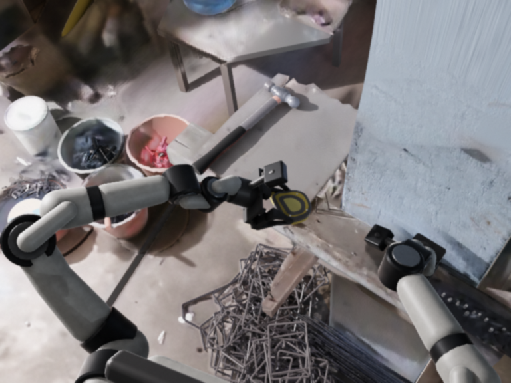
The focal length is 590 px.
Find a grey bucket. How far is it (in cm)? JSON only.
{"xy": [78, 151], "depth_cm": 261.7}
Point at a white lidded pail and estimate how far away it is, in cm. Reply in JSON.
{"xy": [30, 118], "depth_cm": 252.1}
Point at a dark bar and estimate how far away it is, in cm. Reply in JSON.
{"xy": [153, 233], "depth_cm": 246.5}
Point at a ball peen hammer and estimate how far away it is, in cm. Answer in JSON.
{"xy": [273, 102], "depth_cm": 150.5}
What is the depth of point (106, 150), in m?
2.551
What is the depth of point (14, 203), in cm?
245.9
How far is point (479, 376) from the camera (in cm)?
80.8
